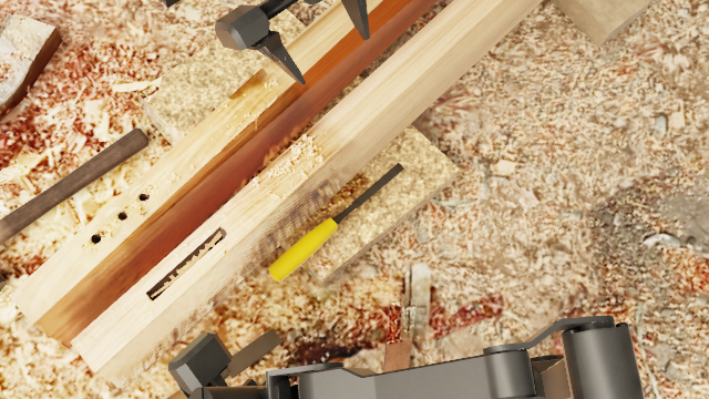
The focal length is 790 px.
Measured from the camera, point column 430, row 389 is 67 cm away.
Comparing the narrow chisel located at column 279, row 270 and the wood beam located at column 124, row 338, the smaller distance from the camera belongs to the wood beam.
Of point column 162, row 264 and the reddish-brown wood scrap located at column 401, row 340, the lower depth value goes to point column 162, row 264.
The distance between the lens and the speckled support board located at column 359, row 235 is 105 cm.
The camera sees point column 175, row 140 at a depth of 112 cm.
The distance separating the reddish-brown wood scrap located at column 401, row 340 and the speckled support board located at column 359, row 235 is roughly 15 cm.
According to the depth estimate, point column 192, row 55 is 112 cm from the camera.
